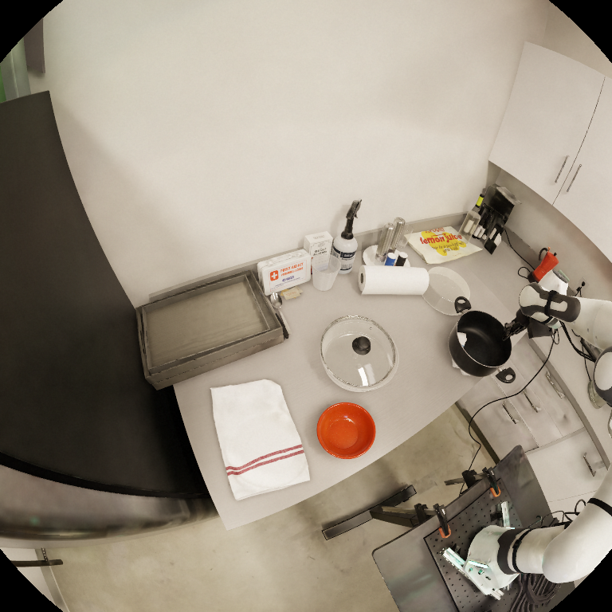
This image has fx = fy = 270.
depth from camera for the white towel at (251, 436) about 27.1 inches
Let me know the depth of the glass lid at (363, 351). about 31.0 inches
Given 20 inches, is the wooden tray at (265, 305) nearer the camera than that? no
